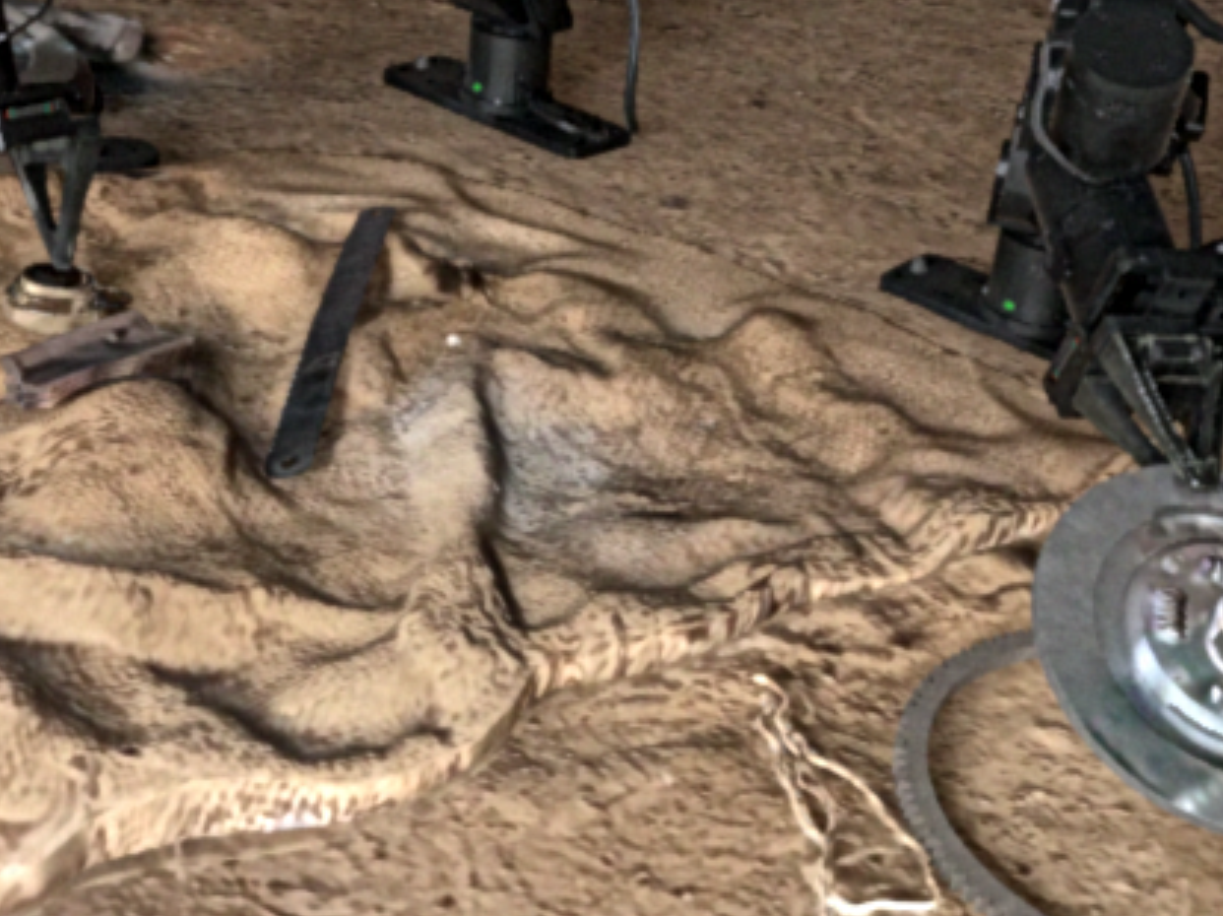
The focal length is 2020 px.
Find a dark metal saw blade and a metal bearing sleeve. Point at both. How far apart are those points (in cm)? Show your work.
Dark metal saw blade: pixel (293, 412), depth ~ 108.7 cm
Metal bearing sleeve: pixel (36, 288), depth ~ 112.0 cm
Offset across the image ~ 16.6 cm
Depth offset = 112.0 - 108.7 = 3.3 cm
Distance = sqrt(offset across the image**2 + depth offset**2) = sqrt(16.6**2 + 3.3**2) = 16.9 cm
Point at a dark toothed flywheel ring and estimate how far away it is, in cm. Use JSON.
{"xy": [914, 808], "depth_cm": 88.0}
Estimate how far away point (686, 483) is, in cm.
113.1
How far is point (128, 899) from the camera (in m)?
0.776
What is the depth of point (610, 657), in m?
0.942
